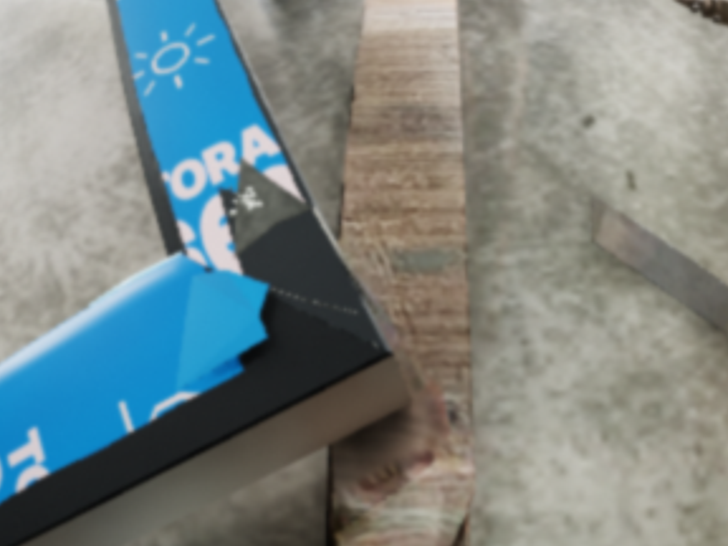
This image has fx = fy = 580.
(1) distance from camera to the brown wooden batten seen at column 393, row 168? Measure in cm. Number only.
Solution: 17.9
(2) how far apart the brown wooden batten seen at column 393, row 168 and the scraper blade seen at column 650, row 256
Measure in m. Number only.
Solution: 0.095
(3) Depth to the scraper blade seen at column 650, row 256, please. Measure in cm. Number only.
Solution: 18.6
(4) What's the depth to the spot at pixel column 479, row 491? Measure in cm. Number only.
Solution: 16.6
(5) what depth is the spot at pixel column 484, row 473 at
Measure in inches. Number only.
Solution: 6.6
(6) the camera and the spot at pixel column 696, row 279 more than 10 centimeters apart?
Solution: Yep.
